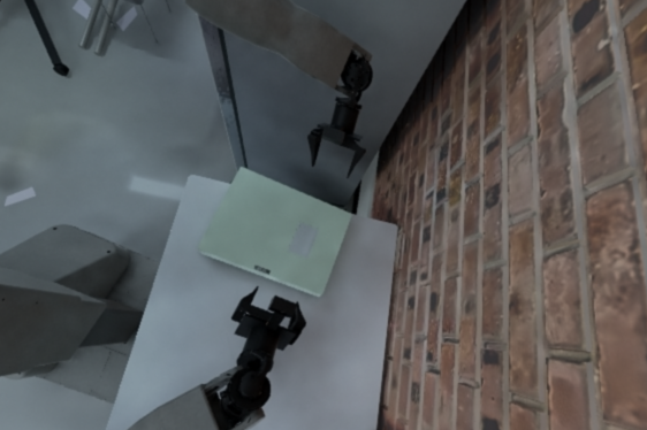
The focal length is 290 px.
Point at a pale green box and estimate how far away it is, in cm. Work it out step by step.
Position in the image: (297, 236)
Opposite edges: (217, 208), (338, 253)
Apparent size = sqrt((338 - 217)**2 + (253 - 208)**2) = 129 px
Real size ~ 31.7 cm
Depth = focal length * real size / apparent size = 290 * 31.7 / 129 = 71.3 cm
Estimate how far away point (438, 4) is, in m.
0.61
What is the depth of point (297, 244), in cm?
74.3
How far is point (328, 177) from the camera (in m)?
1.35
